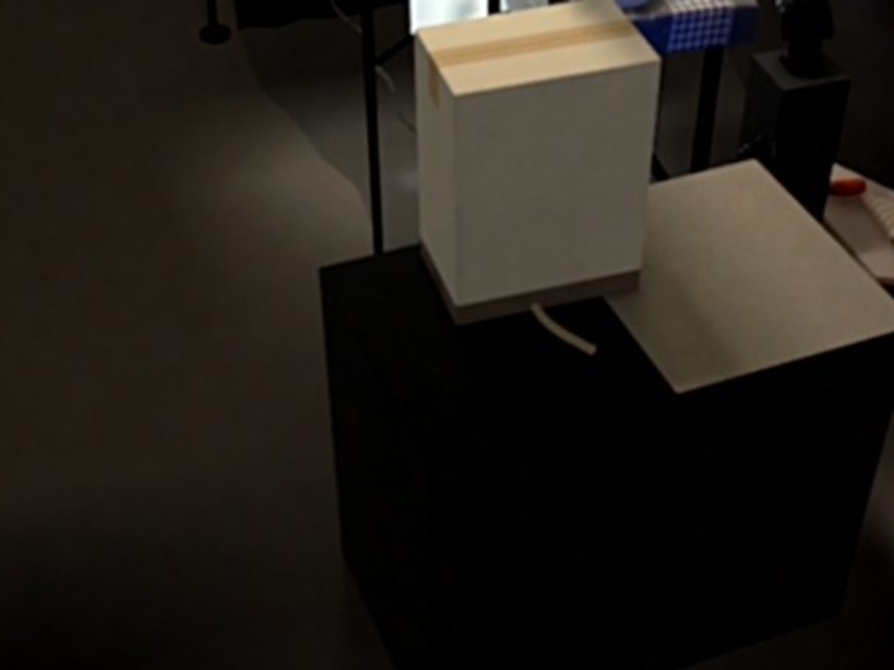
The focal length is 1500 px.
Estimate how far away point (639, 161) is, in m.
2.250
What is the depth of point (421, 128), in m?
2.296
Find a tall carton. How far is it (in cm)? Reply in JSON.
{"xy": [498, 137], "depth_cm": 214.3}
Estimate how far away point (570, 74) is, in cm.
211.2
